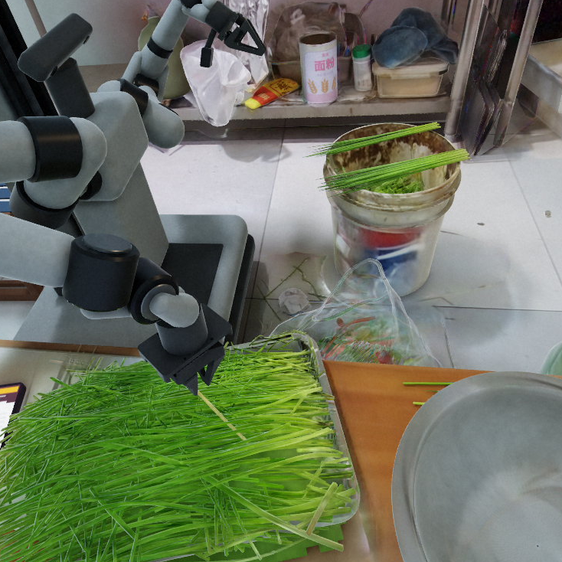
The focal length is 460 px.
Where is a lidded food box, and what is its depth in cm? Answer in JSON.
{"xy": [422, 85], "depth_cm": 158.3}
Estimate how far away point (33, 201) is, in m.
0.71
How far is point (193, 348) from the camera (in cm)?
54.3
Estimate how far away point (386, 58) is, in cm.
154.4
